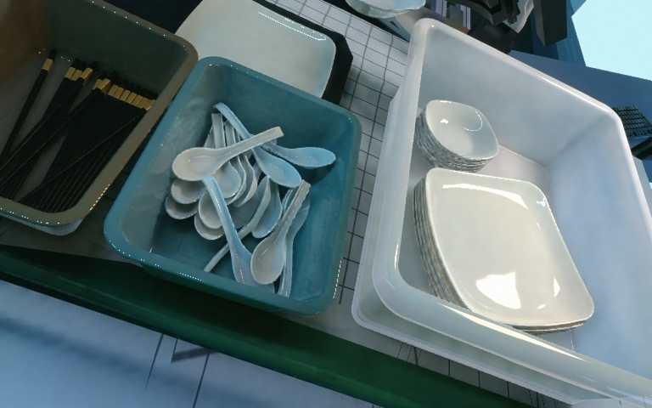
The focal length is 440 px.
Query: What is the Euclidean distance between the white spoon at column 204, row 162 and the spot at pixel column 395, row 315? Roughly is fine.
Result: About 29 centimeters, straight-line.
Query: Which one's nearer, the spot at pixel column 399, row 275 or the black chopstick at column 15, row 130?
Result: The spot at pixel column 399, row 275 is in front.
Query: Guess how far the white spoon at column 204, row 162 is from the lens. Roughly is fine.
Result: I'd say 54 centimeters.
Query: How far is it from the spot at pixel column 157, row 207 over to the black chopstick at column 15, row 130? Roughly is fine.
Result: Close to 19 centimeters.
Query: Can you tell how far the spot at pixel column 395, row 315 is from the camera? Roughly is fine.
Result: 48 centimeters.
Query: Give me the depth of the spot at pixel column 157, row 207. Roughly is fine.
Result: Roughly 49 centimeters from the viewpoint.
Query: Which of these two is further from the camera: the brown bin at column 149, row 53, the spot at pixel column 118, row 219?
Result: Probably the brown bin at column 149, row 53.
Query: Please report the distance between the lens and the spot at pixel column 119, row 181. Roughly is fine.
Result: Its depth is about 52 centimeters.
